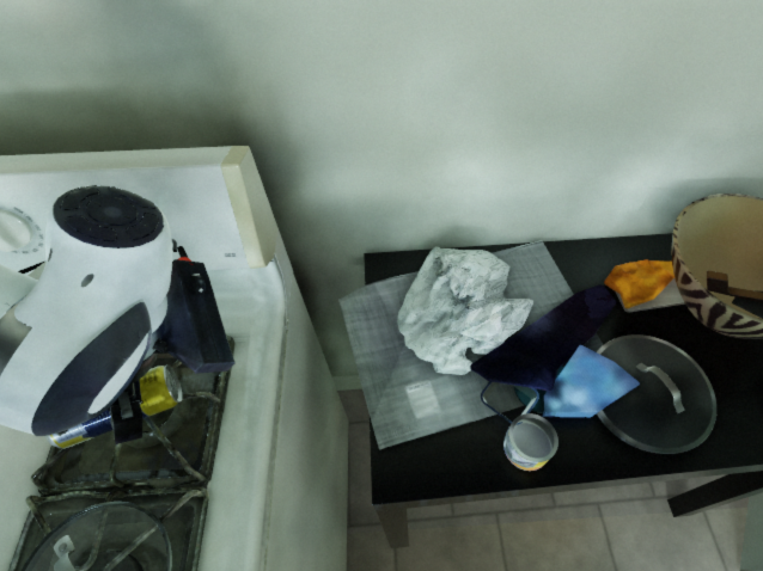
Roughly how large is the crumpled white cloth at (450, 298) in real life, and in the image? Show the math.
Real size ≈ 22.3 cm
Endpoints: (420, 268), (498, 346)
Size in the image = √((498 − 420)² + (346 − 268)²) = 110 px
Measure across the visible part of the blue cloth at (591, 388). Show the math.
Real size ≈ 12.5 cm
Endpoints: (572, 416), (612, 360)
Size in the image = √((612 − 572)² + (416 − 360)²) = 69 px
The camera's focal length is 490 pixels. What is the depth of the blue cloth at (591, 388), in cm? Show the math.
Distance = focal length × real size ÷ size in the image = 490 × 12.5 ÷ 69 = 88.8 cm
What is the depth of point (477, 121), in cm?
80.6
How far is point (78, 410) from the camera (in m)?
0.332
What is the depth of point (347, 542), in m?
1.402
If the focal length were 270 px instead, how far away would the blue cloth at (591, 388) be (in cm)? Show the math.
Distance = focal length × real size ÷ size in the image = 270 × 12.5 ÷ 69 = 48.9 cm
